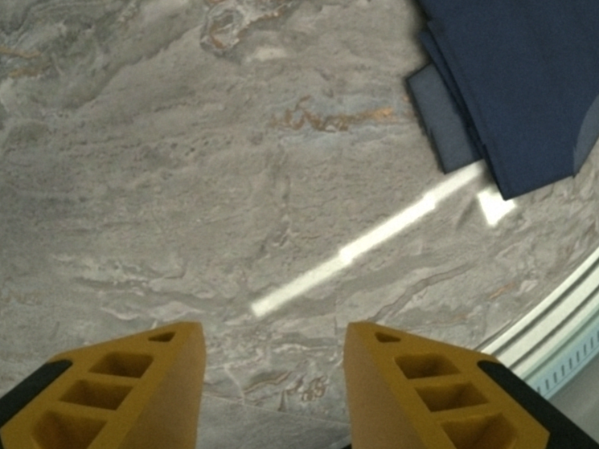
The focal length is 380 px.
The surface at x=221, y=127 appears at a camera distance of 20 centimetres.
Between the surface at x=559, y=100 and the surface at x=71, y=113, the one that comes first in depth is the surface at x=71, y=113.
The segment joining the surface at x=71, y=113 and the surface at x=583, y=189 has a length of 37 centimetres.
